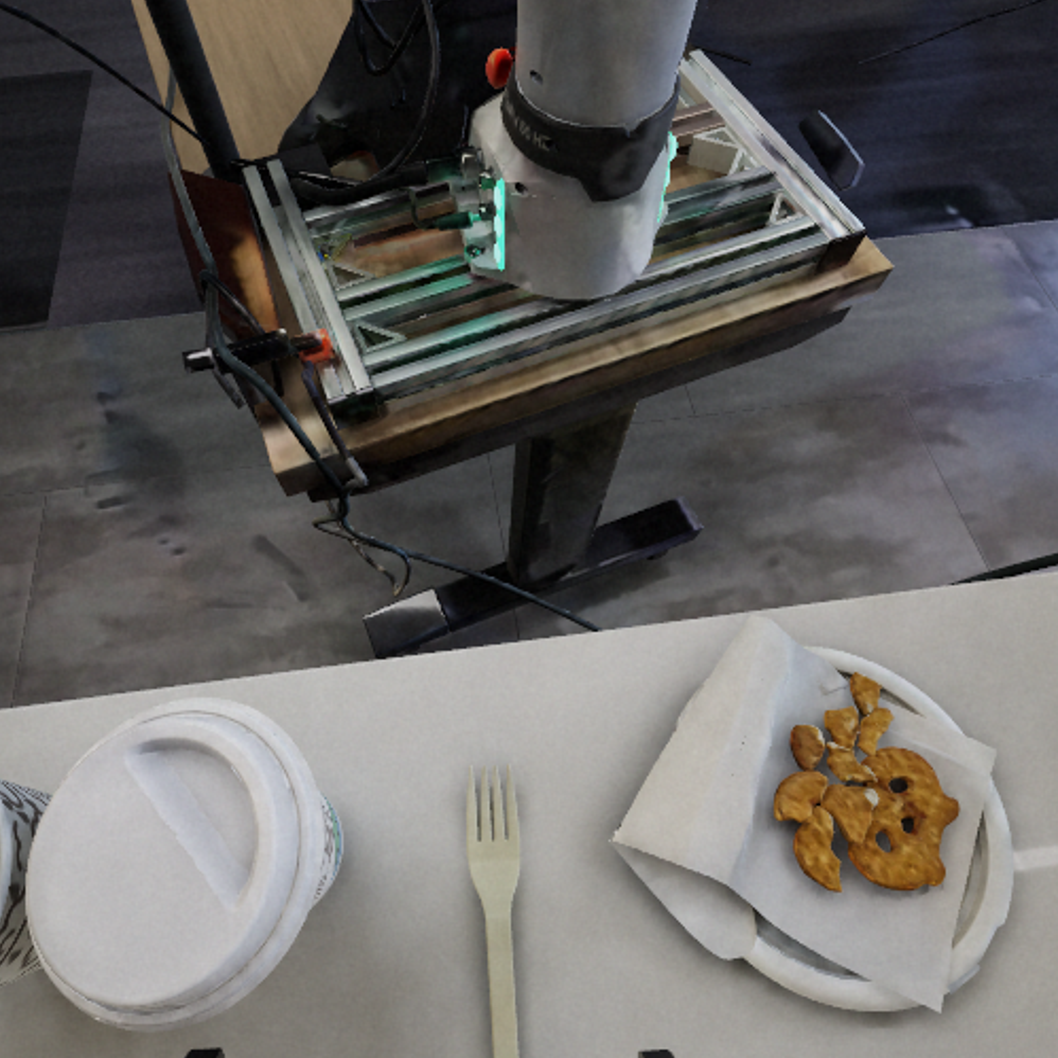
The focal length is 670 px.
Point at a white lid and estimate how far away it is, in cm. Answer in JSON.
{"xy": [168, 919], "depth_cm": 18.9}
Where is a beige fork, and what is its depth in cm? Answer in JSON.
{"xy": [486, 859], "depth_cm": 30.8}
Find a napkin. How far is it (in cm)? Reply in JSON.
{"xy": [675, 821], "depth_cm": 28.0}
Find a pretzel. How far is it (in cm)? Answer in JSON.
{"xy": [813, 857], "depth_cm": 28.9}
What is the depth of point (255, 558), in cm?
132.3
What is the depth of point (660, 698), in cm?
34.0
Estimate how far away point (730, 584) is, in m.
1.288
